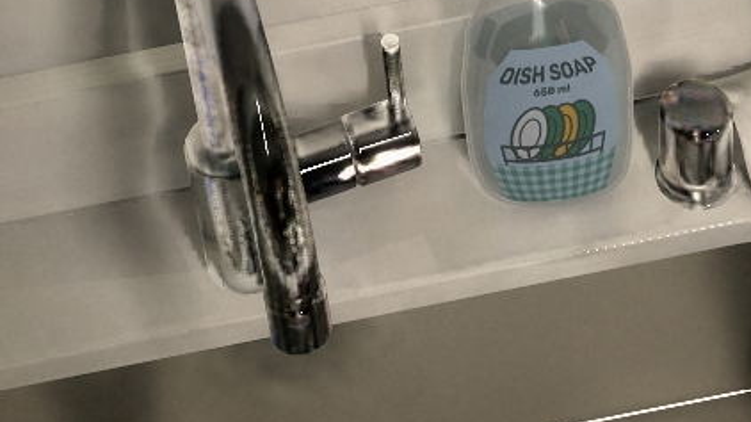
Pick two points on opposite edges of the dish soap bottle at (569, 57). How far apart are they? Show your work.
Physical size ≈ 9.1 cm
Edges: (463, 57), (629, 57)
Size in the image = 629 − 463 = 166 px
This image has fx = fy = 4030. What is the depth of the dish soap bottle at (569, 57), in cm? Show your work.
Distance = focal length × physical size ÷ size in the image = 4030 × 9.1 ÷ 166 = 220.9 cm
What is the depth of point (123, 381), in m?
2.24
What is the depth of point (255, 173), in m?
1.86
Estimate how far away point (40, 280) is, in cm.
224.4
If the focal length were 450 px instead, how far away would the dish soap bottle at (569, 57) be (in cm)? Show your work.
Distance = focal length × physical size ÷ size in the image = 450 × 9.1 ÷ 166 = 24.7 cm
